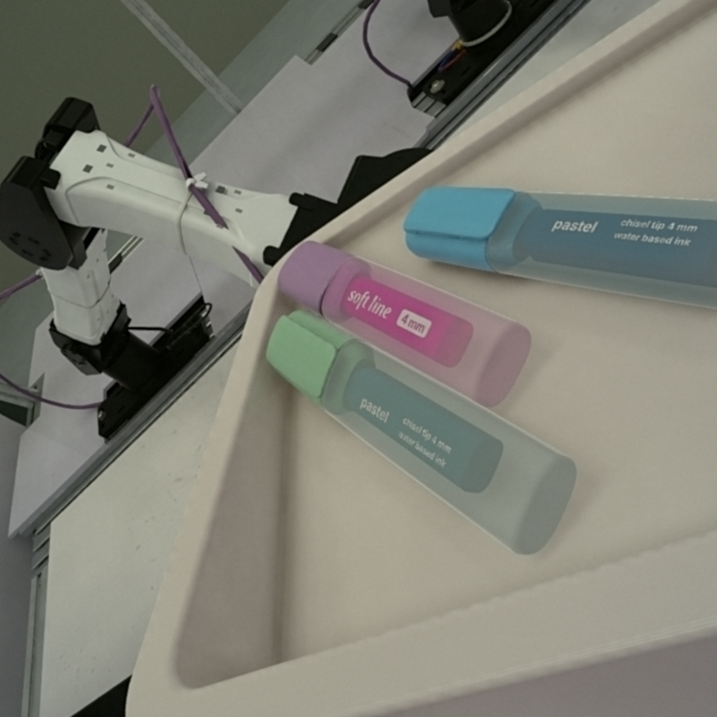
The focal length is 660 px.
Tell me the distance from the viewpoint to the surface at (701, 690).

10.2 cm.

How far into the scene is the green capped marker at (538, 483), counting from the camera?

13.5 cm.

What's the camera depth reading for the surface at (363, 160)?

41.3 cm.

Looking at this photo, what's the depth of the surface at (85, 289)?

64.9 cm.

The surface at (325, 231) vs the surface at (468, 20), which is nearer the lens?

The surface at (325, 231).

